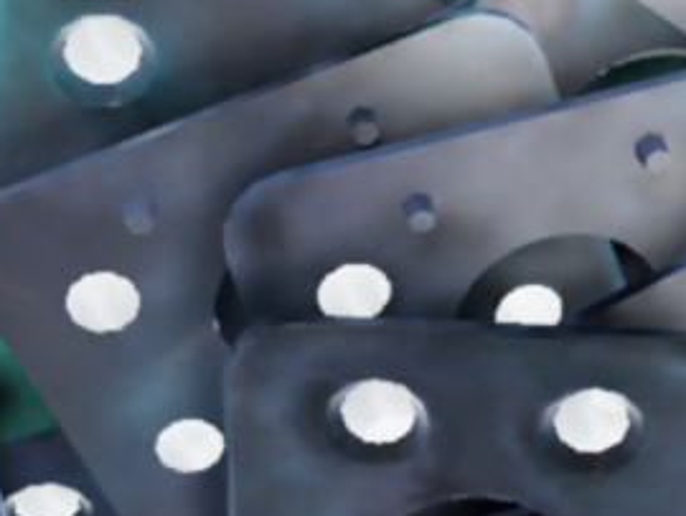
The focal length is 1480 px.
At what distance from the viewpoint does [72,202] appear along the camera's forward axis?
0.131m

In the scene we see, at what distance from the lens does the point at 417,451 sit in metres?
0.131

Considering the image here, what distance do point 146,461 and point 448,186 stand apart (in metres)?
0.043

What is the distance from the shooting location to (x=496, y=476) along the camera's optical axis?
0.132 metres

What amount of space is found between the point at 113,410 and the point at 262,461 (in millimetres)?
18

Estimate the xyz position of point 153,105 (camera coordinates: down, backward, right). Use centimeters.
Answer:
(-1.3, -13.2, -1.7)

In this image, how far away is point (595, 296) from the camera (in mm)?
143

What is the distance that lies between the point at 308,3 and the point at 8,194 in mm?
31

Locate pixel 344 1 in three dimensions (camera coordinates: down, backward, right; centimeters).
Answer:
(-2.2, -12.8, 0.0)

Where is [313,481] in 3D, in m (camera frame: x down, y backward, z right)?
(0.020, -0.134, -0.003)

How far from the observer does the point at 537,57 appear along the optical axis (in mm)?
128

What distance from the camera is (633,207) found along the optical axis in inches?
5.16

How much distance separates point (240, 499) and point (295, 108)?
1.41 inches

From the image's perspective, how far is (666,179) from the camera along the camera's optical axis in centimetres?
13.0

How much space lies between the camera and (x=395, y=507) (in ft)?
0.442

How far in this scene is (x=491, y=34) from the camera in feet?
0.414

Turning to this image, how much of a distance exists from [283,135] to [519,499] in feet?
0.126
